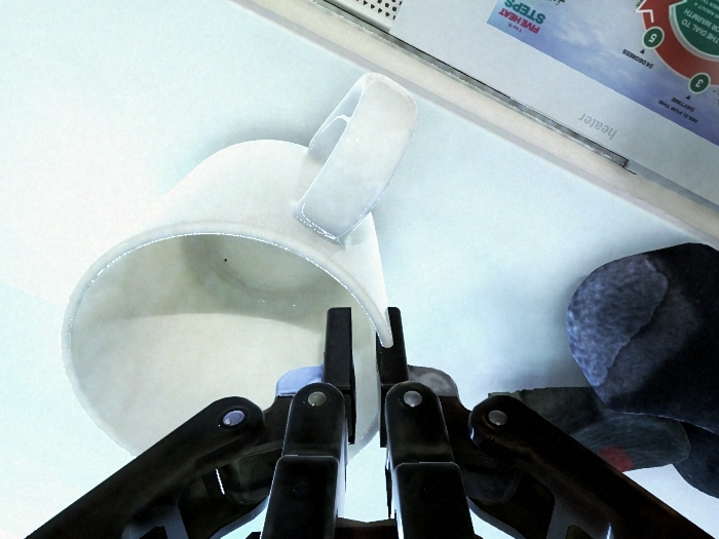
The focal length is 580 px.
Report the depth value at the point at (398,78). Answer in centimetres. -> 22.3 centimeters
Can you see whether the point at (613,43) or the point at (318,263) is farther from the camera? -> the point at (613,43)
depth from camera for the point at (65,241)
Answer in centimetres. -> 26.3 centimeters
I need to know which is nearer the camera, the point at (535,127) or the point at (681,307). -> the point at (681,307)
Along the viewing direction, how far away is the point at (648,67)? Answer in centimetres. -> 35.6 centimeters
